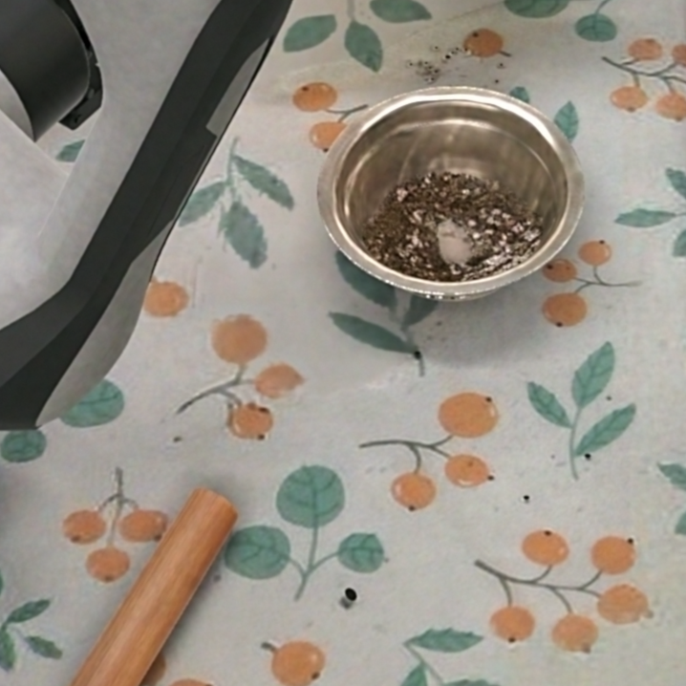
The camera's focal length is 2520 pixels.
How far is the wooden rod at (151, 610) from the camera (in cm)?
114.9
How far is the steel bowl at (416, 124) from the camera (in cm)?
132.9
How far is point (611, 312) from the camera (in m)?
1.275
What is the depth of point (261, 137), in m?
1.366
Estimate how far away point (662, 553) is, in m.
1.189
